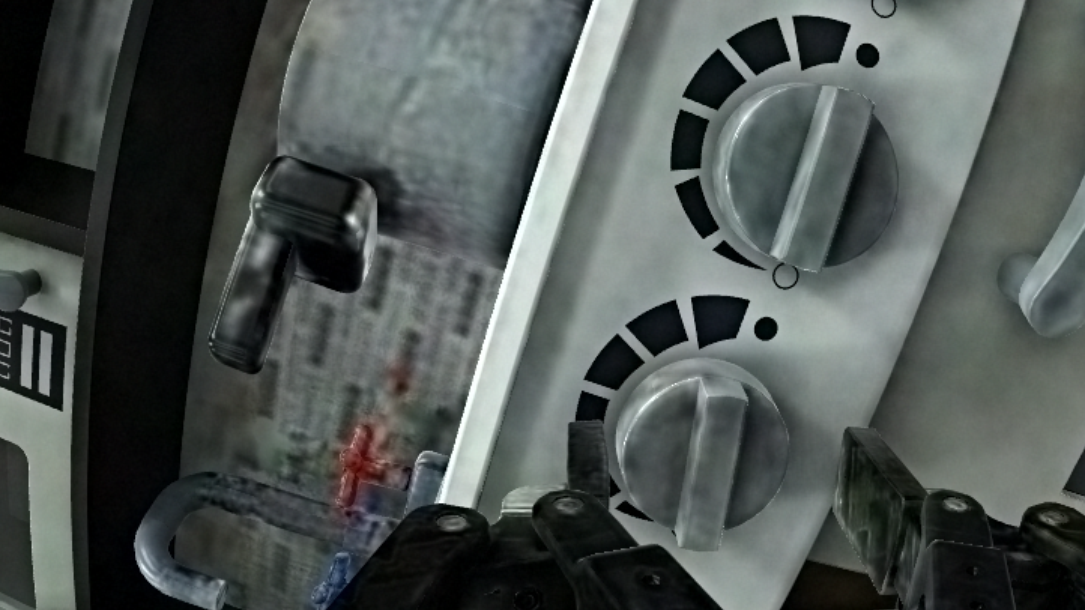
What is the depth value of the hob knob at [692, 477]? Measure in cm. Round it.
17 centimetres.
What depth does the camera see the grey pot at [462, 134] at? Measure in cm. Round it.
22 centimetres.
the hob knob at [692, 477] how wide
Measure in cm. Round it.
4 centimetres.
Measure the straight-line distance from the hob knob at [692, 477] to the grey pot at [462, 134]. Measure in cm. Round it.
13 centimetres.
